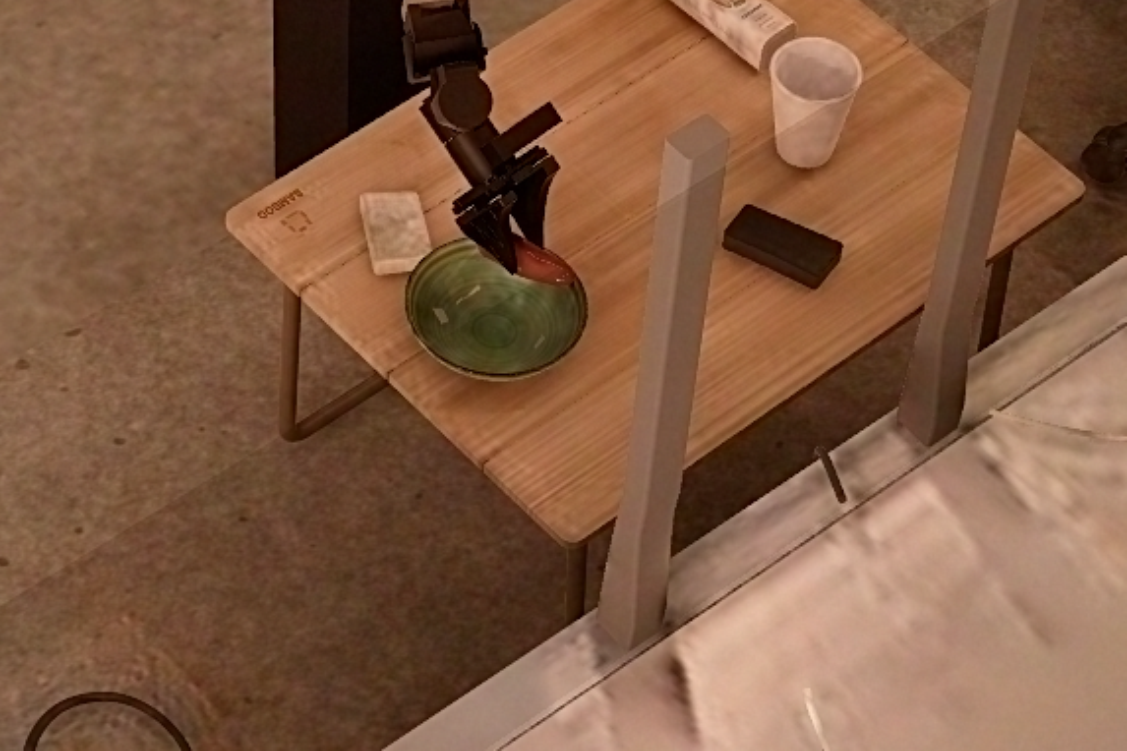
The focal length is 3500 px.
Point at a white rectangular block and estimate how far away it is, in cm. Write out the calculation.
Pixel: (394, 217)
Endpoints: (366, 236), (424, 224)
Size in the image = √((424 - 366)² + (236 - 224)²) = 59 px
Real size ≈ 6.7 cm
Depth = focal length · real size / size in the image = 3500 · 6.7 / 59 = 397.5 cm
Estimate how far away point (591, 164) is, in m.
3.99
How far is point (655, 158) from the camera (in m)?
4.00
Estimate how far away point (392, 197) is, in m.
3.92
